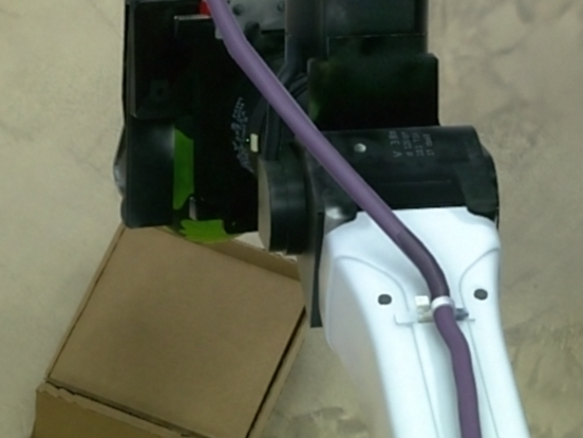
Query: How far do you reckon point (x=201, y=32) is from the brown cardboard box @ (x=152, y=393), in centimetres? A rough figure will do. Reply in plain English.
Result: Point (x=201, y=32) and the brown cardboard box @ (x=152, y=393) are 25 centimeters apart.
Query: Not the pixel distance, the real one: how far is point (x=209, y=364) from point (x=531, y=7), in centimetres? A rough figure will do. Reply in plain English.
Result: The 3D distance between point (x=209, y=364) and point (x=531, y=7) comes to 33 centimeters.
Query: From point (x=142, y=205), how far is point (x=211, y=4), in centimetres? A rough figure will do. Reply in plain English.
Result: A string stretched from point (x=142, y=205) to point (x=211, y=4) would measure 22 centimeters.
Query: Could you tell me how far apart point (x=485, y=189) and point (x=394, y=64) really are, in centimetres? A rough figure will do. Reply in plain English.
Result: The Euclidean distance from point (x=485, y=189) to point (x=394, y=64) measures 8 centimeters.
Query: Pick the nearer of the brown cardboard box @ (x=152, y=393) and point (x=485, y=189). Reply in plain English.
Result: Between the brown cardboard box @ (x=152, y=393) and point (x=485, y=189), the lens is nearest to point (x=485, y=189).
